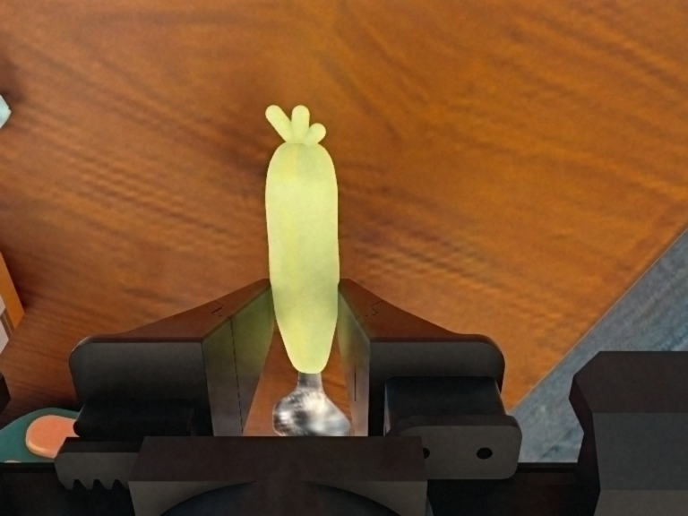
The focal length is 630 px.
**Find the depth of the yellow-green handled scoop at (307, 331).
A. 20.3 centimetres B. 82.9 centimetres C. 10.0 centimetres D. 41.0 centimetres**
A

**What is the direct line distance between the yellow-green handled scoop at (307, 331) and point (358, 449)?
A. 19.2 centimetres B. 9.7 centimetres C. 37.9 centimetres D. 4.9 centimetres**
B

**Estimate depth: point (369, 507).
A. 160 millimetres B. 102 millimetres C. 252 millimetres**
B

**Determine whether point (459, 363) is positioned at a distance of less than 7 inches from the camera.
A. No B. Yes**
B

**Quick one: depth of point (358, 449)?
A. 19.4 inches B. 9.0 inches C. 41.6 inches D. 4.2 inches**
D

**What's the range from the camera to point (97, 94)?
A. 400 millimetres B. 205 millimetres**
B

